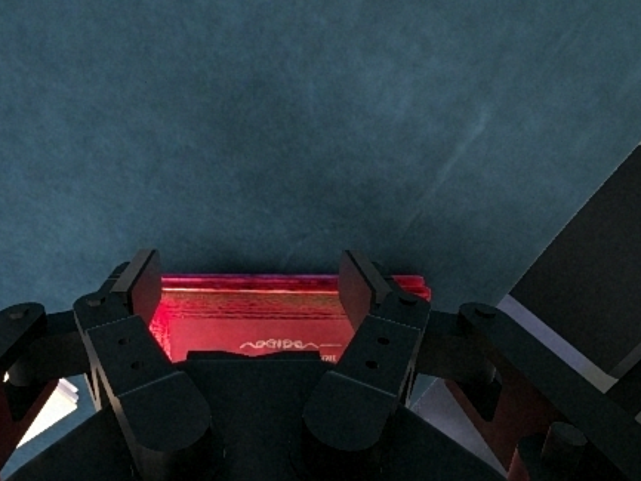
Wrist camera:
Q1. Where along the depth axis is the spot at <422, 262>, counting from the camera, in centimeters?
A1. 22 cm.

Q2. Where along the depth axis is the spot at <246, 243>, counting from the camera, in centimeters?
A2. 19 cm.

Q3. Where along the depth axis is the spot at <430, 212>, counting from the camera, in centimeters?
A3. 21 cm.

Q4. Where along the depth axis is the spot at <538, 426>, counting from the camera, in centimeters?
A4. 9 cm.

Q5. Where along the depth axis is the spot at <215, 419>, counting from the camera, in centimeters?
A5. 7 cm.

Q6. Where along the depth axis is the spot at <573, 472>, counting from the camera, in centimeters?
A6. 8 cm.

